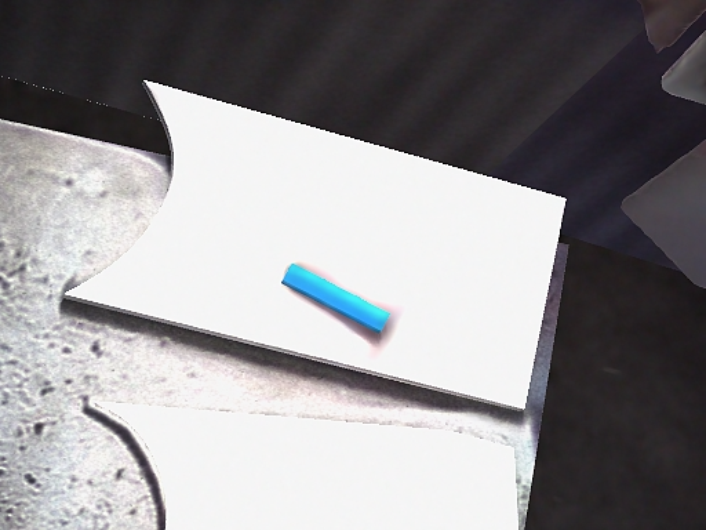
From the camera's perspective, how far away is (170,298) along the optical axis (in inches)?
68.26

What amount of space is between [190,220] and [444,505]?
1.157 ft

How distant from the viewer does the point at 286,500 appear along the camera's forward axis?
1718 millimetres

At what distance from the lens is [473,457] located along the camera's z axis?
1.774 meters

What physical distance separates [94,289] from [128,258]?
0.143 ft

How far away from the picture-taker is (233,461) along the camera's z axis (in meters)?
1.719

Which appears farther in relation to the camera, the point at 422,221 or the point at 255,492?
the point at 422,221

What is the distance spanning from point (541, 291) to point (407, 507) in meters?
0.255

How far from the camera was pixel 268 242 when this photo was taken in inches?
69.93

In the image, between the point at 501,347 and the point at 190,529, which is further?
the point at 501,347

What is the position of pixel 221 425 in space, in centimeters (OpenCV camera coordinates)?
(-11.9, 14.6, 172.5)

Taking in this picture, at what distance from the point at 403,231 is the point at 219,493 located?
31.1cm

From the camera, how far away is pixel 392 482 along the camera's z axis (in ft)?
5.733

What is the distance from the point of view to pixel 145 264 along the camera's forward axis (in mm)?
1737

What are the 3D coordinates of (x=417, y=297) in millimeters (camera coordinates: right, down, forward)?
(61, 31, 1802)

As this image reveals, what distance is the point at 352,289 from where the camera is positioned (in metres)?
1.786
